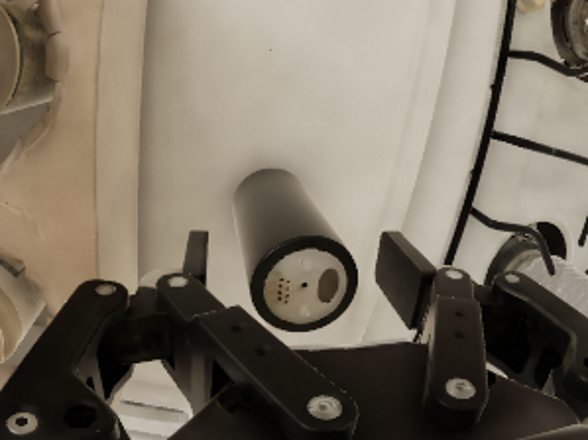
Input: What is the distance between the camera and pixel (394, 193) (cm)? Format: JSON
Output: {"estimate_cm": 24.3}
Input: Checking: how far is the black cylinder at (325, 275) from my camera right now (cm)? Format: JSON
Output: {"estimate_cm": 14.8}
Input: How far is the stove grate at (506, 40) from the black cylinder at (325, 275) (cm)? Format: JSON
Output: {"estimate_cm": 22.8}
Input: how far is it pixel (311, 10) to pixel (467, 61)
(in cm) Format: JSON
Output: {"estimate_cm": 12.6}
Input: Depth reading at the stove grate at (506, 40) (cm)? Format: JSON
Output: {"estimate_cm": 26.2}
